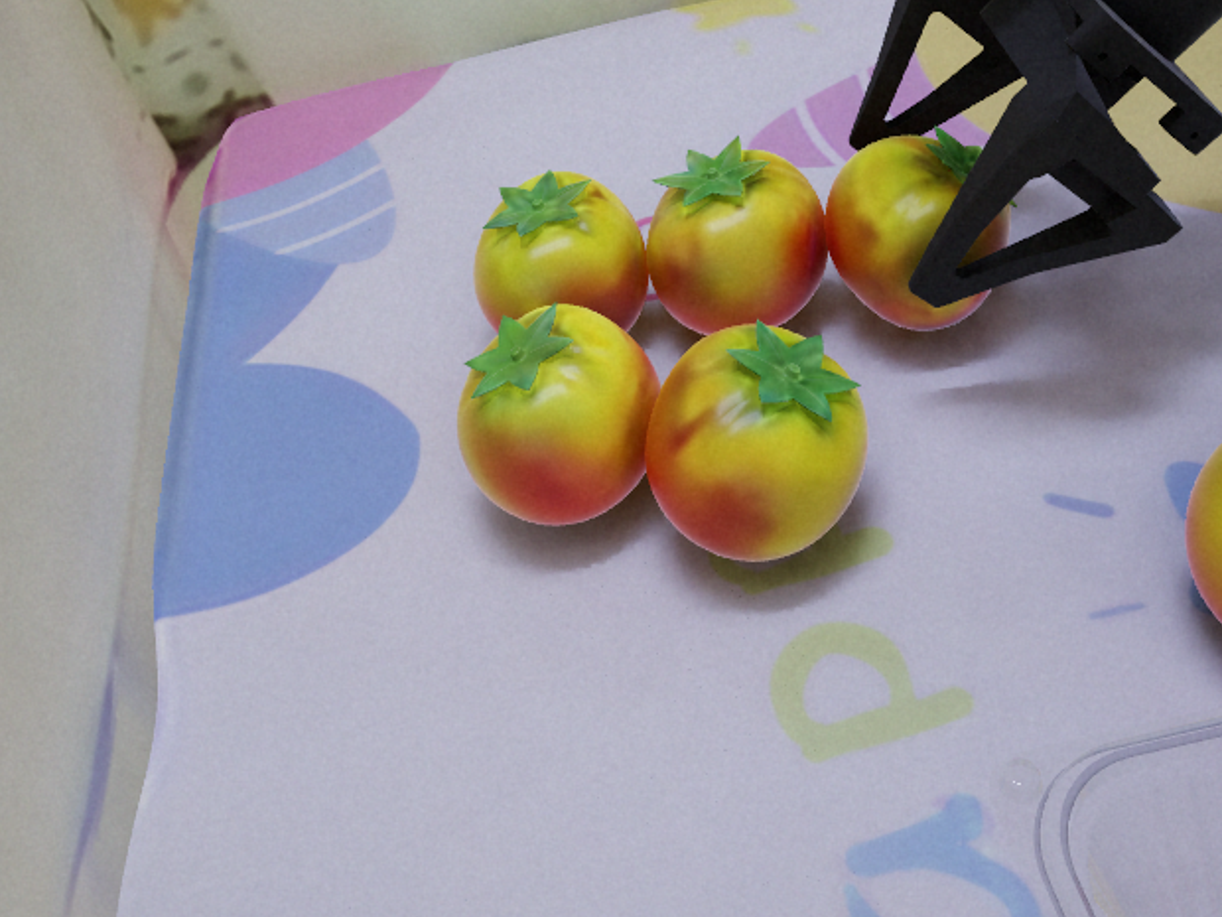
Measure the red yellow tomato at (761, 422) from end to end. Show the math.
Actual span ≈ 7.3 cm
Opposite edges: (728, 557), (785, 329)
Span in pixels = √((785 − 728)² + (557 − 329)²) = 235 px
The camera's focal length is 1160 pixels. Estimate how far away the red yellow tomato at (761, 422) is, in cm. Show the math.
Distance from the camera = focal length × actual span ÷ span in pixels = 1160 × 7.3 ÷ 235 = 36.0 cm
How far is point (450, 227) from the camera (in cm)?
54.8
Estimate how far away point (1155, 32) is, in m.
0.356
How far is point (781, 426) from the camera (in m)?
0.334
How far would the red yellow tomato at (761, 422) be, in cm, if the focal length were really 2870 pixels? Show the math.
Distance from the camera = focal length × actual span ÷ span in pixels = 2870 × 7.3 ÷ 235 = 89.2 cm
